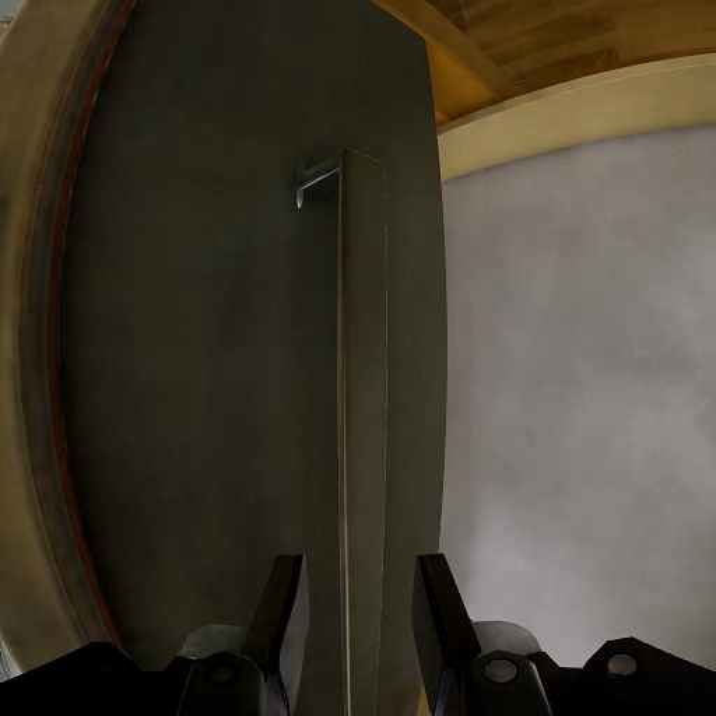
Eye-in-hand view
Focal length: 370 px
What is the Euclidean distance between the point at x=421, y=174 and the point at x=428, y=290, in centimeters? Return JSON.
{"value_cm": 6.8}

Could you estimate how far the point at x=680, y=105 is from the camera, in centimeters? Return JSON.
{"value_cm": 18.0}

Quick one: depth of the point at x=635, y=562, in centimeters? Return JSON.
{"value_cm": 26.0}

